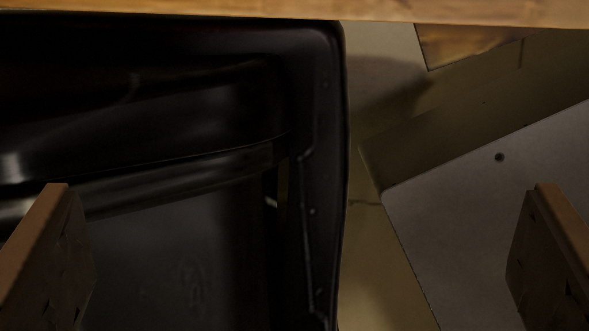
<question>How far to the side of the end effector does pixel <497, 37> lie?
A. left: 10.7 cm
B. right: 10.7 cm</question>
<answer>B.</answer>
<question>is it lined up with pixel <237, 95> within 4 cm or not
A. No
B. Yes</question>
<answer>A.</answer>
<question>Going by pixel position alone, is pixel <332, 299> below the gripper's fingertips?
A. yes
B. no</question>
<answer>A.</answer>
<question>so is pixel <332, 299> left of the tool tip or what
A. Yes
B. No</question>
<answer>B.</answer>
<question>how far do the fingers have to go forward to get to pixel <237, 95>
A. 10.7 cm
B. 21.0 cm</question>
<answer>B.</answer>
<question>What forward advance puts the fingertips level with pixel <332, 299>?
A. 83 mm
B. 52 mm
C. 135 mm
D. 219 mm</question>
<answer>D.</answer>
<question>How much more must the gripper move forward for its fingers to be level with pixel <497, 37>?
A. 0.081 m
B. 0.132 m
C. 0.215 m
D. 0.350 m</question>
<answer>C.</answer>
